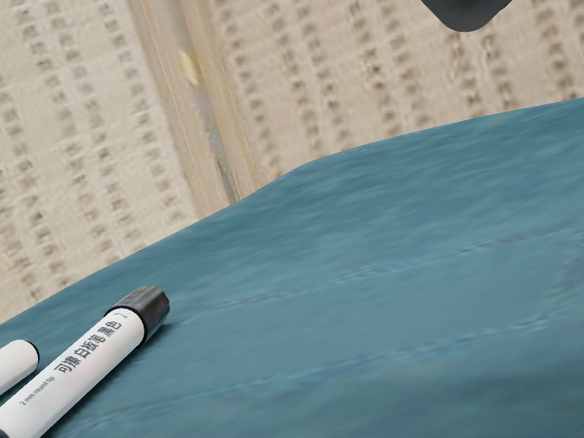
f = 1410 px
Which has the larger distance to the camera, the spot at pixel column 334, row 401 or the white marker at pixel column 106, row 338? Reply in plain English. Looks like the white marker at pixel column 106, row 338.
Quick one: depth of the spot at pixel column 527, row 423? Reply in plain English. About 30.8 centimetres from the camera.
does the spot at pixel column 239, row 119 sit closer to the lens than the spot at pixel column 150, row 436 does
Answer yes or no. no
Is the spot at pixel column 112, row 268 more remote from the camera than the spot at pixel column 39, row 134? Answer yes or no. no
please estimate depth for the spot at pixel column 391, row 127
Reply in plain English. I'd say 94.7 centimetres.
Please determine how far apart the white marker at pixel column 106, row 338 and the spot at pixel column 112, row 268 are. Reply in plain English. That's roughly 22.7 centimetres.
